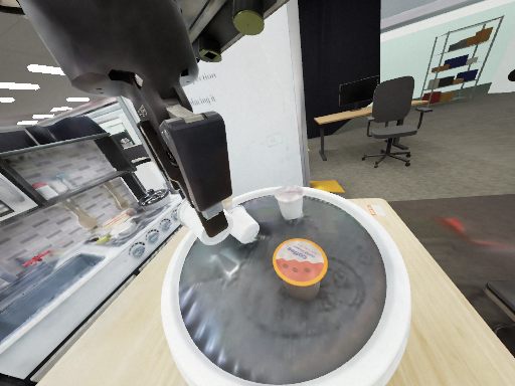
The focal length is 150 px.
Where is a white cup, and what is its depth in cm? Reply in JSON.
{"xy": [288, 205], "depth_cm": 24.3}
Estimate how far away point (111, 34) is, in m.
0.068
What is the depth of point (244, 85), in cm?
87.0
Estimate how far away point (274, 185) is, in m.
1.181
